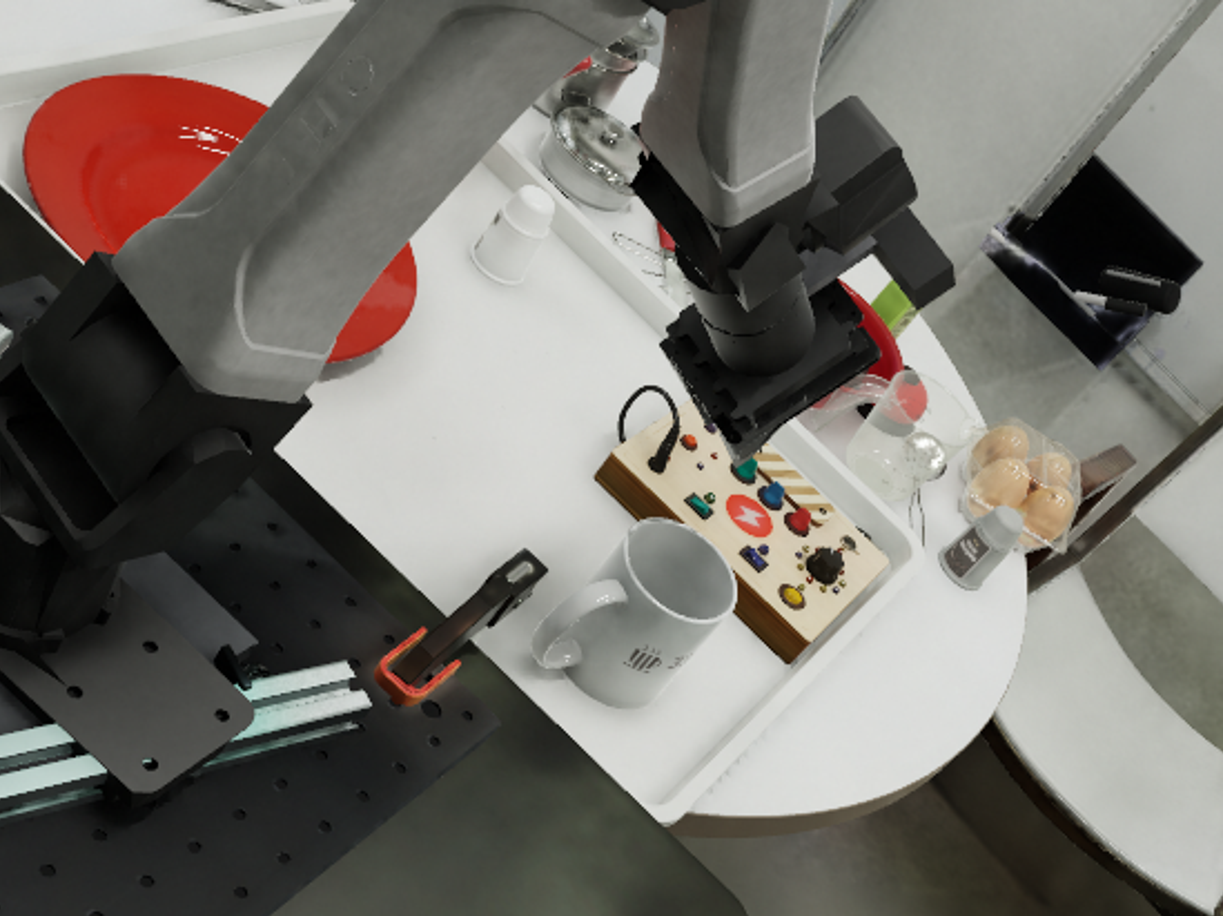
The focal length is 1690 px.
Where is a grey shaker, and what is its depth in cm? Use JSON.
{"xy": [1003, 522], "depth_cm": 136.4}
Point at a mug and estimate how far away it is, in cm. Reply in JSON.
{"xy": [653, 609], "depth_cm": 101.2}
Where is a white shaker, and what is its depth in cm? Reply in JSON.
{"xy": [529, 226], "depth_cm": 124.5}
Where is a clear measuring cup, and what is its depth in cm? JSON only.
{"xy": [892, 471], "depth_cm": 137.6}
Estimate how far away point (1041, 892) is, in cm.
243.3
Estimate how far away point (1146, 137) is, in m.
2.156
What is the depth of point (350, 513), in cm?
104.9
